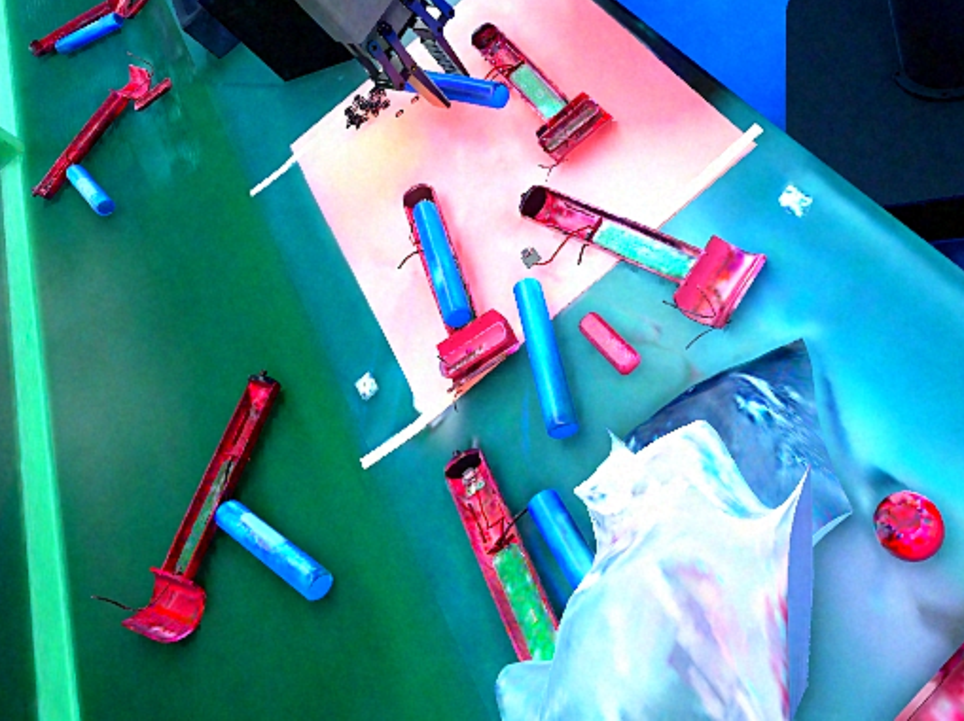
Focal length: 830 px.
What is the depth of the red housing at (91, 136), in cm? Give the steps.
Actual span ≈ 23.8 cm
Endpoints: (43, 197), (145, 70)
Span in the image = √((145 − 43)² + (197 − 70)²) = 163 px
Distance from the camera = focal length × actual span / span in the image = 830 × 23.8 / 163 = 121.2 cm
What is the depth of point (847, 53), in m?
1.41
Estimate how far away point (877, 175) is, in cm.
126.7
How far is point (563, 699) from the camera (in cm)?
43.0
